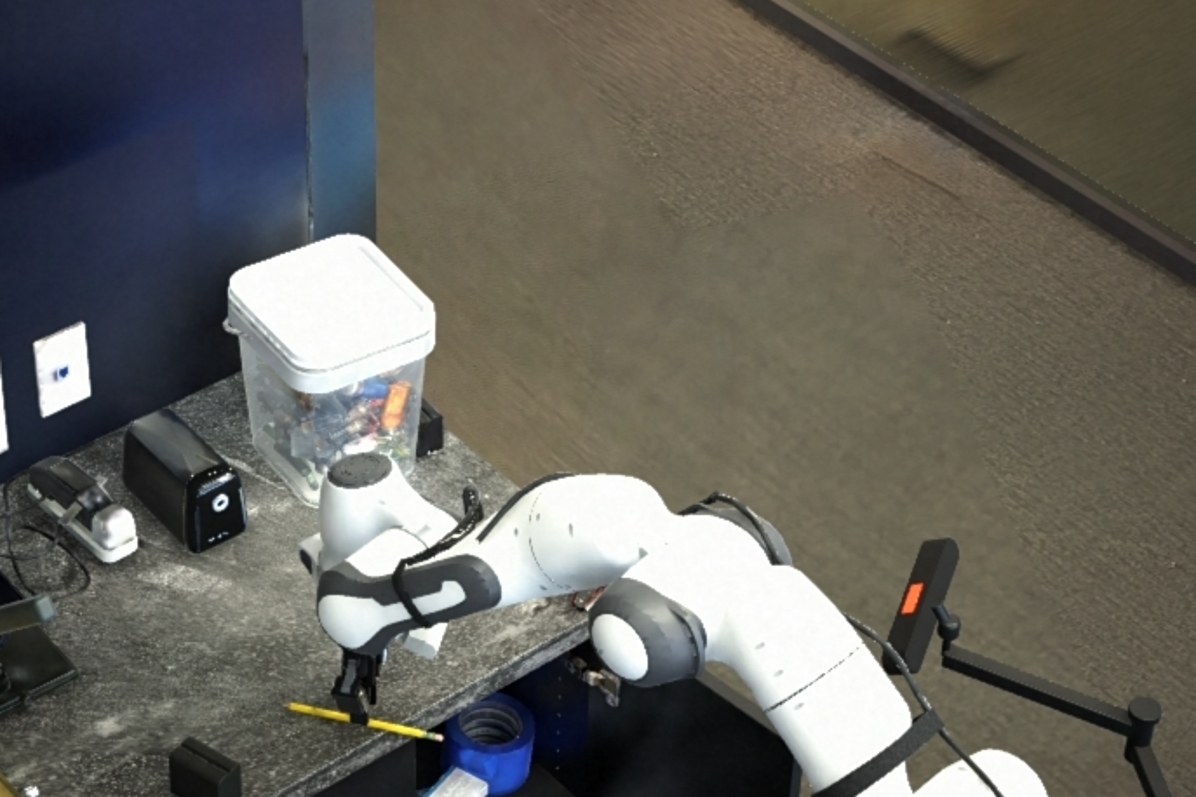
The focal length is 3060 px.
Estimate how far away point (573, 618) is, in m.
3.534
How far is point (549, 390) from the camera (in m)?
5.200
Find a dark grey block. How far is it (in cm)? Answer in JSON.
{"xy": [194, 766], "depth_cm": 326.1}
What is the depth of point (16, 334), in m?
3.591
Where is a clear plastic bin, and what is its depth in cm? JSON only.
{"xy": [324, 415], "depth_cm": 357.2}
